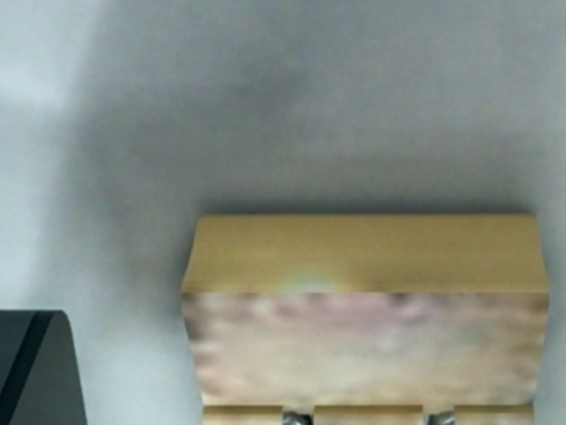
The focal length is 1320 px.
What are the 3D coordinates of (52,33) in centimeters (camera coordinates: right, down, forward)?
(-2.0, -1.6, 11.7)

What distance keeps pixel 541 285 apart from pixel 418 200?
17 millimetres

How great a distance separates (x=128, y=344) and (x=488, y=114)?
0.044 m

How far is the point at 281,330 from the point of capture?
0.381 feet

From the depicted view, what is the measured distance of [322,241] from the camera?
120 millimetres

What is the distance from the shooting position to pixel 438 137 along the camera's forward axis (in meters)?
0.120

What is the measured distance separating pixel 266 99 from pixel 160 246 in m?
0.019

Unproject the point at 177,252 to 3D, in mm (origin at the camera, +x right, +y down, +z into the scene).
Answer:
(-10, 4, 128)

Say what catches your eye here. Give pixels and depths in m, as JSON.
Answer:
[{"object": "pale yellow binder clip", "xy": [385, 347], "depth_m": 0.117}]

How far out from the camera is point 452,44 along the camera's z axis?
0.115 meters

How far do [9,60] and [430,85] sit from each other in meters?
0.037

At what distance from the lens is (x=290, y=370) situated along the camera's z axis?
121 mm

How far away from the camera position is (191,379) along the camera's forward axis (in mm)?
136

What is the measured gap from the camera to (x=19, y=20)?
0.117 metres

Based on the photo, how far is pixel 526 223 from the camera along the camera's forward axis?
12.1 cm
